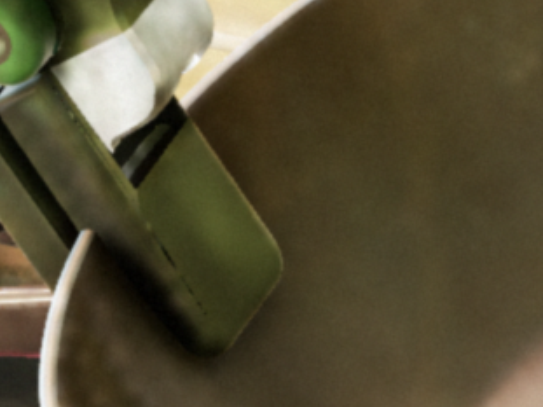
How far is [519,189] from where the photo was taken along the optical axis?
0.58m

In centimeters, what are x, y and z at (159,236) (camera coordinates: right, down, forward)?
(-1.2, 0.4, 54.0)

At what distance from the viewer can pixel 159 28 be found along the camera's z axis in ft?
1.75

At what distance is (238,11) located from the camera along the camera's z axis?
918 mm

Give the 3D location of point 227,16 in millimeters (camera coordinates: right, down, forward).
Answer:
(-8, -35, 920)

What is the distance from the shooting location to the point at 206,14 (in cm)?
54.2

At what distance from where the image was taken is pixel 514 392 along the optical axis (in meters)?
0.56

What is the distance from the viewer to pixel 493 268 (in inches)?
22.62

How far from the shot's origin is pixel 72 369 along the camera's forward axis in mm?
520

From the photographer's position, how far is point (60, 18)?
0.53 m

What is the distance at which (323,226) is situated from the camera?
56.7 cm

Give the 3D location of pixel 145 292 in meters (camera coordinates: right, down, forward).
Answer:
(-0.014, 0.010, 0.542)
